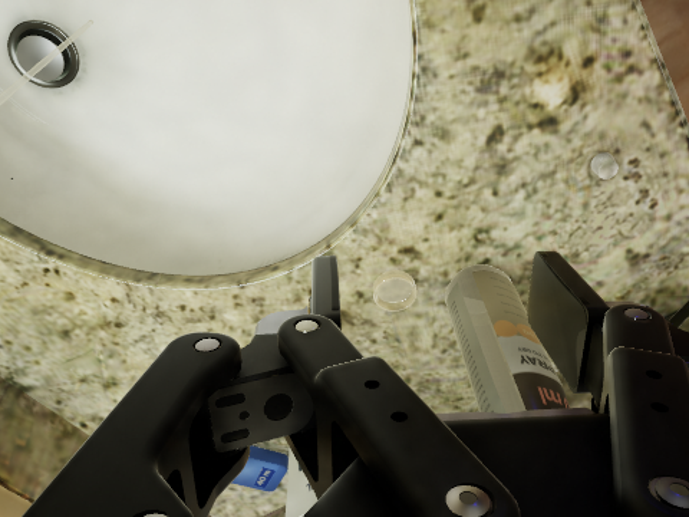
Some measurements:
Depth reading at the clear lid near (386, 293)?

484 mm

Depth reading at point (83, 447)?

92 mm

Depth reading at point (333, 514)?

81 mm

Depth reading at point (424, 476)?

78 mm

